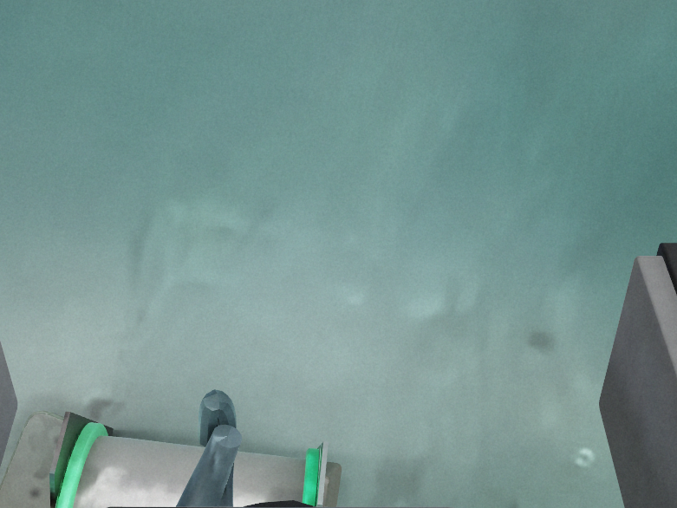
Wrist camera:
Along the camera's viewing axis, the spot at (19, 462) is 428 millimetres out.
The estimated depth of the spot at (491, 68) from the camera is 471 millimetres.
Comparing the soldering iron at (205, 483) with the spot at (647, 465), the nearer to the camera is the spot at (647, 465).
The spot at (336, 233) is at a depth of 456 millimetres.
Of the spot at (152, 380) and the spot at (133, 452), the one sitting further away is the spot at (152, 380).
